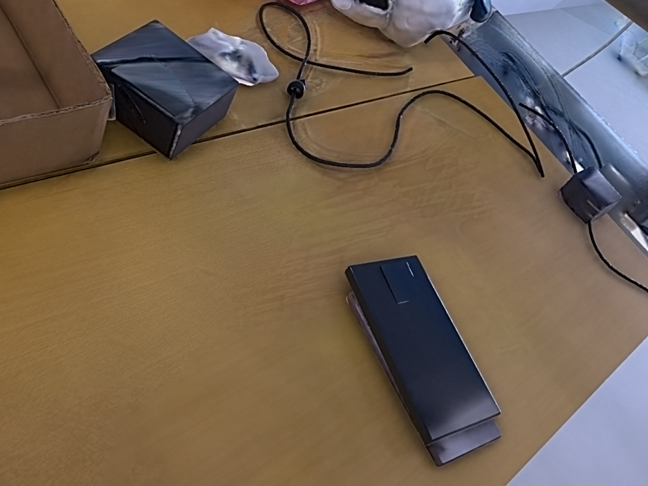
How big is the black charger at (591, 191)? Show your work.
True span ≈ 5.9 cm
Edges: (571, 210), (605, 179)
Span in pixels = sqrt((605 - 571)^2 + (210 - 179)^2) = 46 px
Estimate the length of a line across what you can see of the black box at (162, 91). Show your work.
True span ≈ 11.5 cm
Edges: (103, 47), (210, 128)
Span in pixels = sqrt((210 - 103)^2 + (128 - 47)^2) = 134 px
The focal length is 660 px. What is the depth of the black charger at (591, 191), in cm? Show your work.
Depth = focal length * true span / span in pixels = 660 * 5.9 / 46 = 84.7 cm
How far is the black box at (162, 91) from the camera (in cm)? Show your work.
Depth = focal length * true span / span in pixels = 660 * 11.5 / 134 = 56.6 cm
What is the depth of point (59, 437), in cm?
41.1
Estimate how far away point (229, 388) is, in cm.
48.1
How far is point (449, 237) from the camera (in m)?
0.694
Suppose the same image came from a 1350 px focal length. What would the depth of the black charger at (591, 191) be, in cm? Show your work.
Depth = focal length * true span / span in pixels = 1350 * 5.9 / 46 = 173.2 cm
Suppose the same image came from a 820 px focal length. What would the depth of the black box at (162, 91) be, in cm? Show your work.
Depth = focal length * true span / span in pixels = 820 * 11.5 / 134 = 70.4 cm
